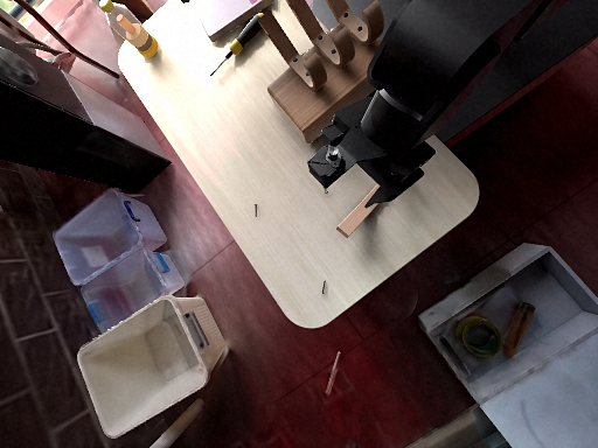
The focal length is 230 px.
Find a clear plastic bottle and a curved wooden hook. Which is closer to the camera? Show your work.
Clear plastic bottle: at (122, 27), depth ≈ 47.7 cm
Curved wooden hook: at (313, 77), depth ≈ 35.8 cm
Comparison: 35.8 < 47.7
Answer: curved wooden hook
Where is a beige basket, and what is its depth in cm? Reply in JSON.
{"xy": [176, 354], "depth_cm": 97.8}
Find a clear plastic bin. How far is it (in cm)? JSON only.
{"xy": [119, 236], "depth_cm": 108.7}
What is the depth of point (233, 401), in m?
0.918
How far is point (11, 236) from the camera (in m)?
0.942
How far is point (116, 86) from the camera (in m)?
1.175
